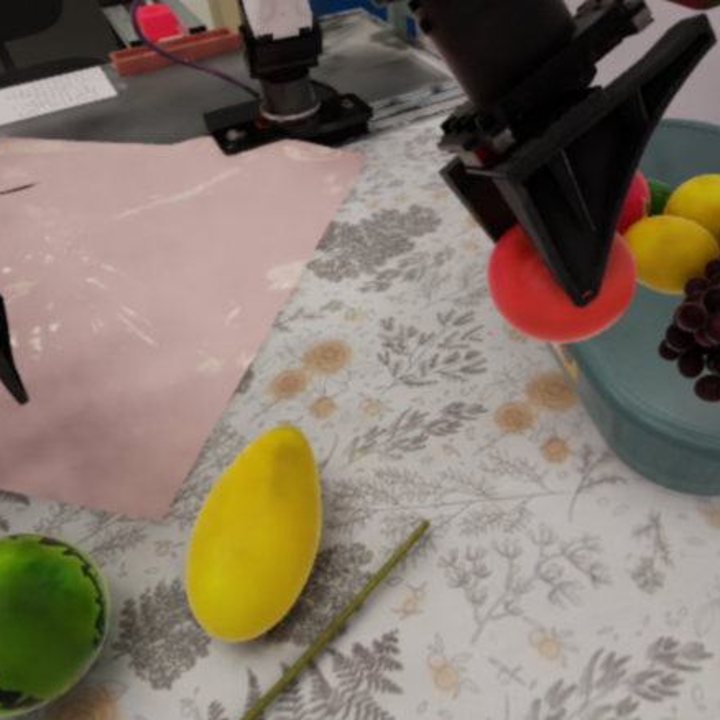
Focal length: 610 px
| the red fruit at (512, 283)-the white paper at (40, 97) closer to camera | red fruit |
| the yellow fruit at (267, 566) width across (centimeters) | 6.9 |
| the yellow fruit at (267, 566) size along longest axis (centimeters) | 11.6 |
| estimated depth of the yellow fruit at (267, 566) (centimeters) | 31.4 |
